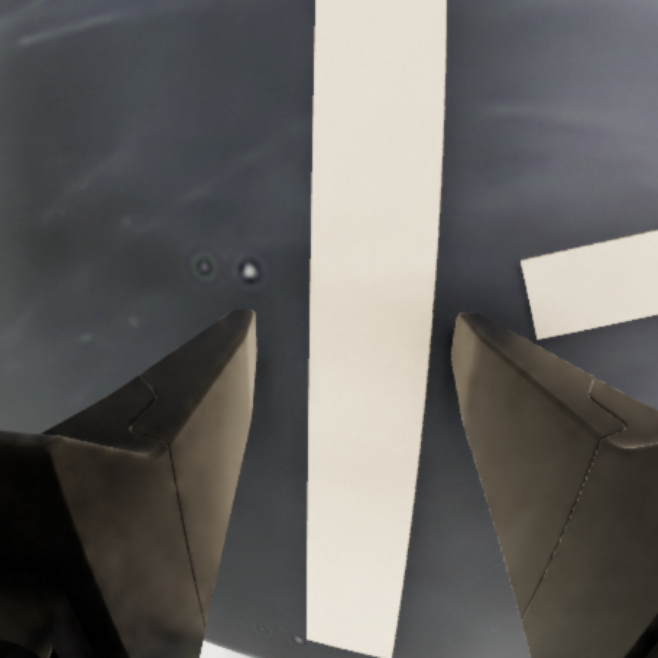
From where this photo was taken, how far away is the narrow beige cardboard offcut at pixel <584, 301>?
=> ~4.1 inches
Say the depth of the beige cardboard strip at pixel <375, 151>.
=> ~4.3 inches
Compute the norm of the vector from the beige cardboard strip at pixel <375, 151> to the narrow beige cardboard offcut at pixel <584, 301>.
=> ~2.0 inches
Is the surface at <297, 473> located more distant from the camera compared to the surface at <443, 365>?
=> Yes
Need to know how much deeper the surface at <427, 162> is than the surface at <119, 437>.
=> ~1.9 inches
What's the distance to the surface at <554, 104> from the camera position?
=> ~3.8 inches
